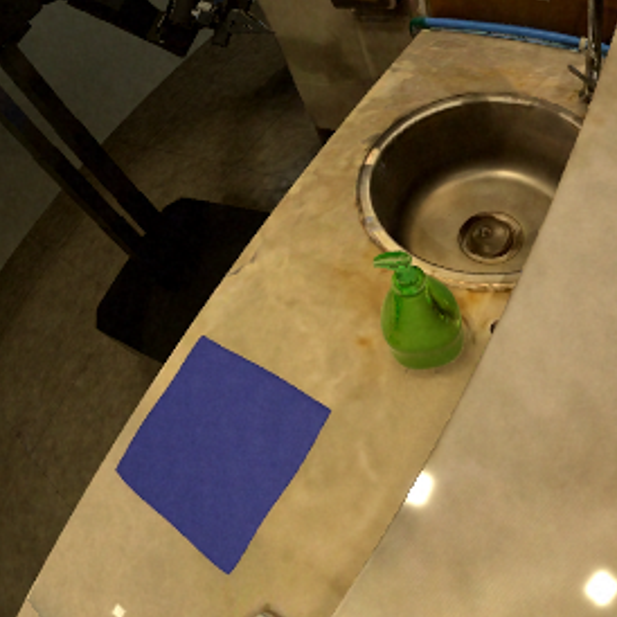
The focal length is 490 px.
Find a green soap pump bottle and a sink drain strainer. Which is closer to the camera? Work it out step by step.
Green soap pump bottle: at (437, 323), depth ≈ 47.2 cm
Sink drain strainer: at (483, 233), depth ≈ 79.0 cm
Comparison: 47.2 < 79.0
Closer to the camera: green soap pump bottle
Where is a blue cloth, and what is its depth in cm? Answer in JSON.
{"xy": [226, 410], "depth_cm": 59.7}
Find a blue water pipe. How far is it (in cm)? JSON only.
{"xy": [528, 32], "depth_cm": 77.1}
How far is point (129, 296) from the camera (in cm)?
160.8
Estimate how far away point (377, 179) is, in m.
0.745
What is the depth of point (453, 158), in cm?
84.7
